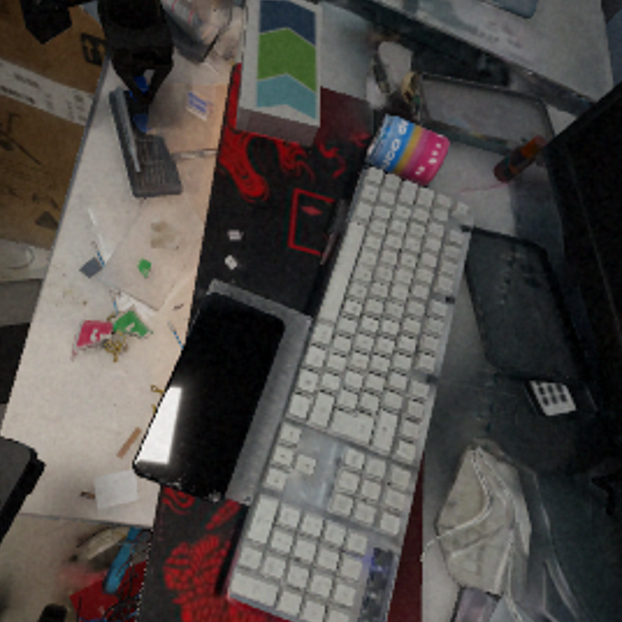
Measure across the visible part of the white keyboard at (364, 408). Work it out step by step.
Real size: about 13.1 cm
Edges: (290, 389), (429, 425)
Apparent size = sqrt((429 - 290)^2 + (425 - 389)^2) = 144 px
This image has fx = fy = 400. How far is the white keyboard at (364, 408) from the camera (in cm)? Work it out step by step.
Distance from the camera = focal length * real size / apparent size = 400 * 13.1 / 144 = 36.4 cm
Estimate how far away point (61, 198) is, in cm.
105.7
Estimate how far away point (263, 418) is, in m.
0.340
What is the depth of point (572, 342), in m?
0.435
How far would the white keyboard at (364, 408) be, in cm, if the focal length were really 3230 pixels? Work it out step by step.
Distance from the camera = focal length * real size / apparent size = 3230 * 13.1 / 144 = 293.8 cm
